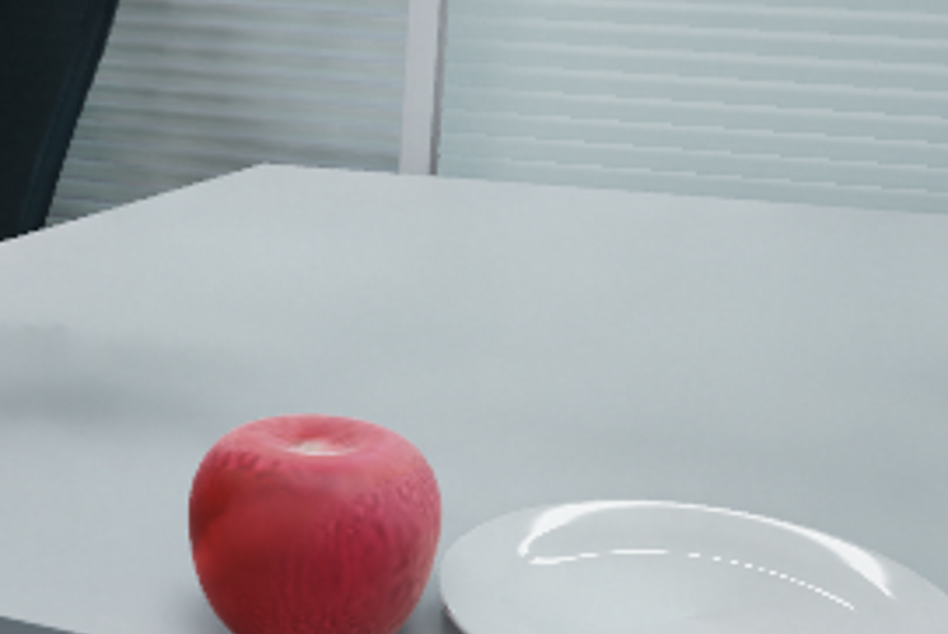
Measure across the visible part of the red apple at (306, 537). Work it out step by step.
Actual span ≈ 7.1 cm
Opposite edges: (189, 537), (440, 537)
Apparent span = 440 − 189 = 251 px
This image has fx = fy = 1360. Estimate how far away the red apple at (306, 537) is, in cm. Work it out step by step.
Distance = focal length × actual span ÷ apparent span = 1360 × 7.1 ÷ 251 = 38.5 cm
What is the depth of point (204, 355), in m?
0.70
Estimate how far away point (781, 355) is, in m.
0.73
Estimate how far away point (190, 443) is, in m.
0.57
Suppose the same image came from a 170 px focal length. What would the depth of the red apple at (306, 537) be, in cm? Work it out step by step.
Distance = focal length × actual span ÷ apparent span = 170 × 7.1 ÷ 251 = 4.8 cm
